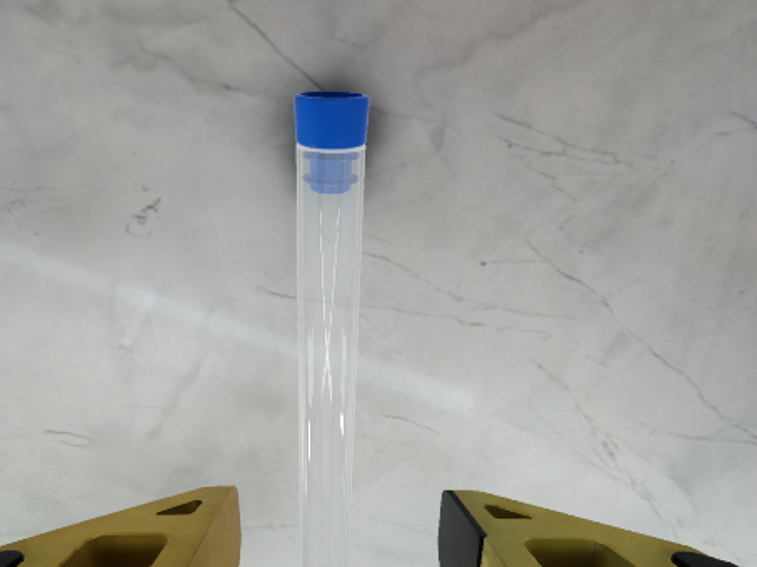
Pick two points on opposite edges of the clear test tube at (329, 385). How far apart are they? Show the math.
Physical span ≈ 1.4 cm
Edges: (298, 385), (355, 385)
Span in the image = 355 - 298 = 57 px
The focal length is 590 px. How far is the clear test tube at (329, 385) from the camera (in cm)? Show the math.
Distance from the camera = focal length * physical span / span in the image = 590 * 1.4 / 57 = 14.5 cm
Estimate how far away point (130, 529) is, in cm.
7.7
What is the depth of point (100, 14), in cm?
12.5
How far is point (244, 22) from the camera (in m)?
0.126
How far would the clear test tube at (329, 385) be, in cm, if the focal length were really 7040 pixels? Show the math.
Distance from the camera = focal length * physical span / span in the image = 7040 * 1.4 / 57 = 172.9 cm
